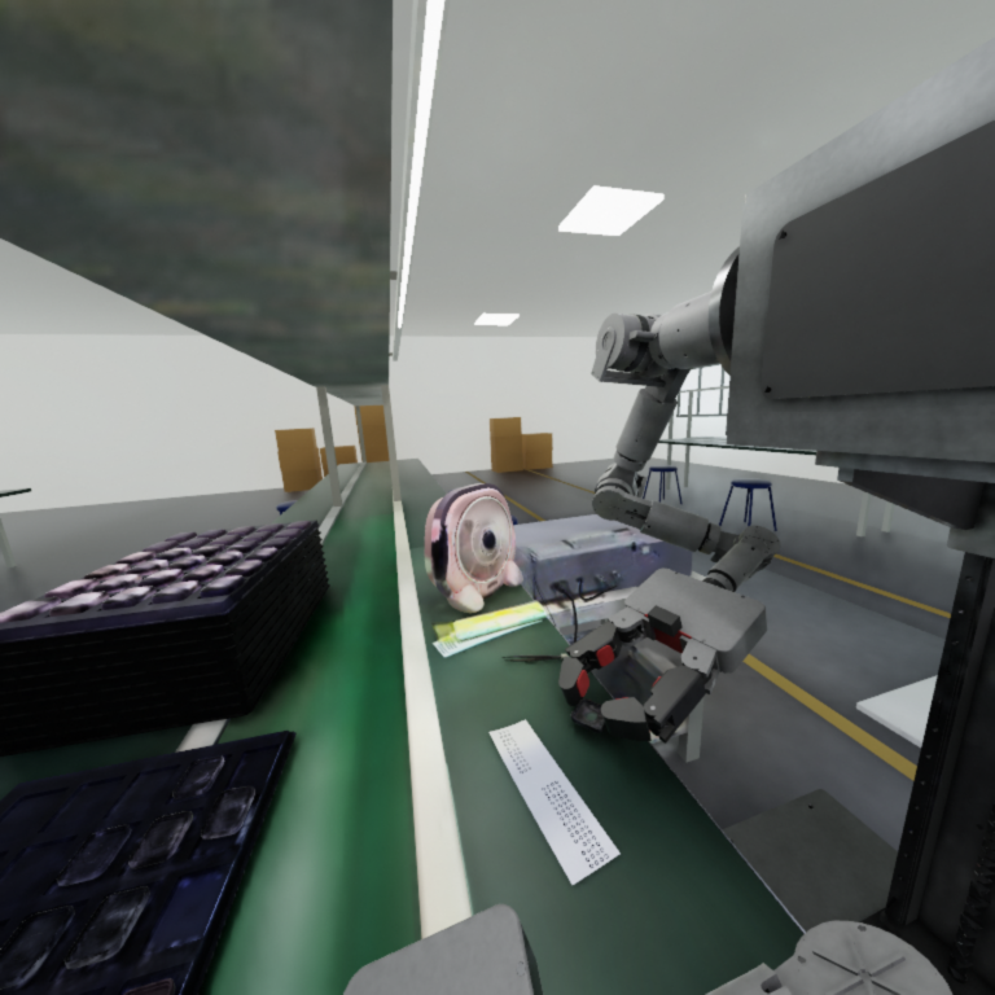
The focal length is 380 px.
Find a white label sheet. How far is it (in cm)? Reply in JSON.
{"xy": [522, 745], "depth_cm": 51.4}
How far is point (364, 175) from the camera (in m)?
0.30
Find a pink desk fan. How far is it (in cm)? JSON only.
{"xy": [469, 569], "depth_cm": 87.8}
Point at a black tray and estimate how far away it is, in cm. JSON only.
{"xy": [165, 932], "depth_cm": 33.4}
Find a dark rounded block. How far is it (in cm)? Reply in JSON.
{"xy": [99, 947], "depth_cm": 32.2}
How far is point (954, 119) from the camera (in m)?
0.23
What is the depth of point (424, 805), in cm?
44.2
